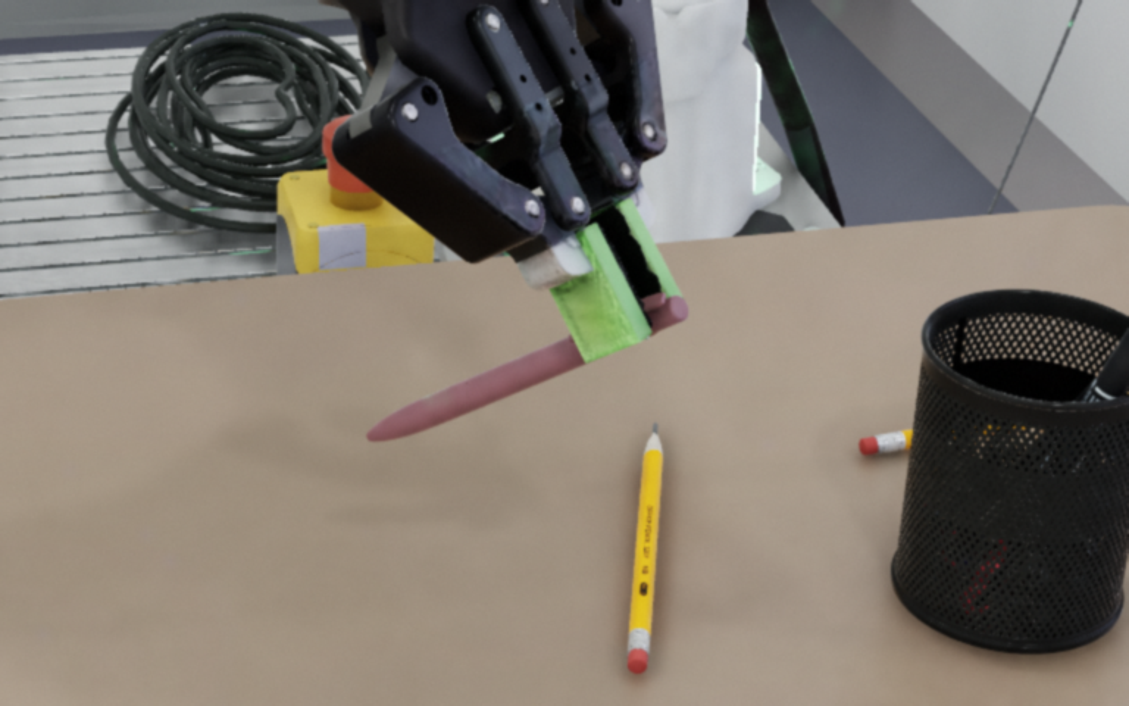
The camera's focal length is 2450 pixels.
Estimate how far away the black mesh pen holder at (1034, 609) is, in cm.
87.1
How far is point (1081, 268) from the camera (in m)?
1.112
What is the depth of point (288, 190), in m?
1.315
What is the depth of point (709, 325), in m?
1.049
